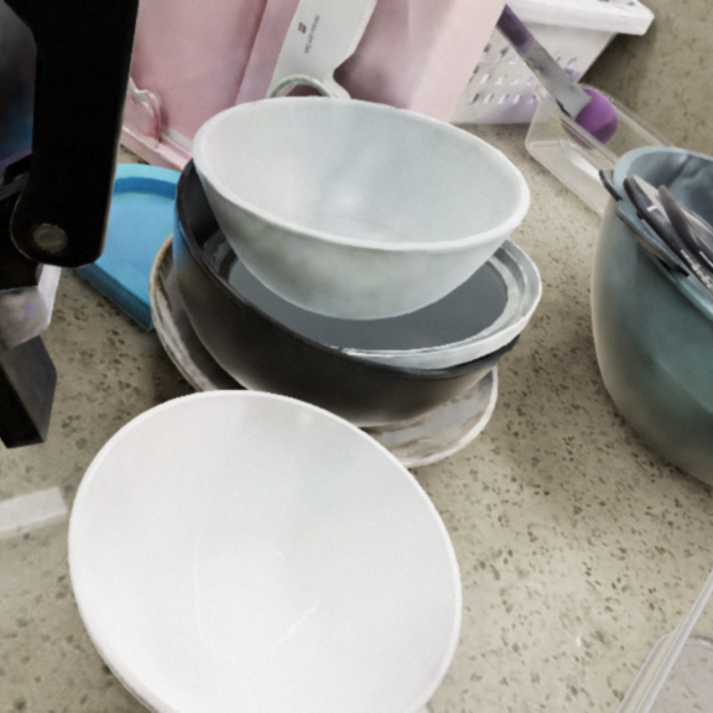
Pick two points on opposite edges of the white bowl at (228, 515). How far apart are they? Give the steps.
Real span ≈ 12.6 cm
Endpoints: (68, 551), (453, 551)
Span in the image = 453 - 68 = 385 px
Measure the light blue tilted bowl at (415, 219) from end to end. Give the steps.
Real span ≈ 12.3 cm
Endpoints: (201, 184), (508, 235)
Span in the image = √((508 - 201)² + (235 - 184)²) = 311 px
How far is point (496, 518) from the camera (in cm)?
37.5
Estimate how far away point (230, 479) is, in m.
0.295
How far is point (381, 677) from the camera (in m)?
0.251
